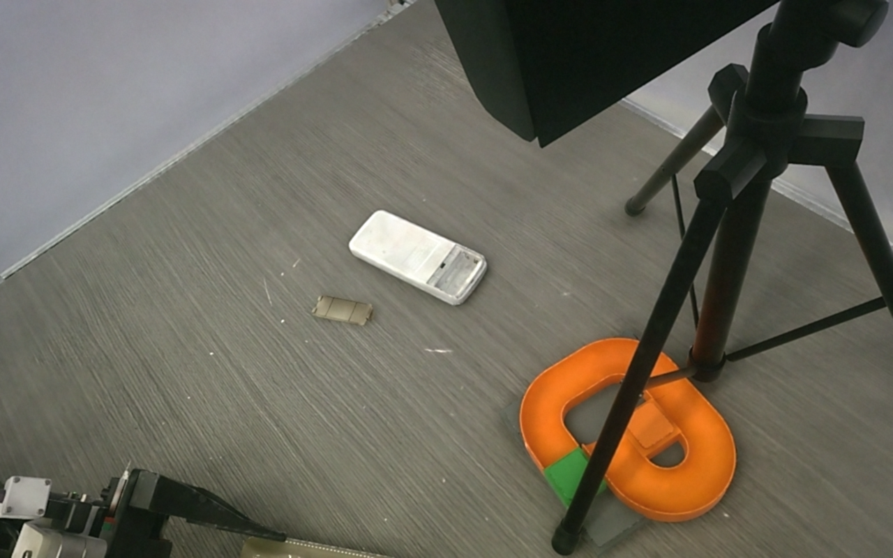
### Am I right that the white remote control is wider than 98 mm?
no

### Can you tell how far the white remote control is from the camera? Answer in a sentence.
The camera is separated from the white remote control by 609 mm.

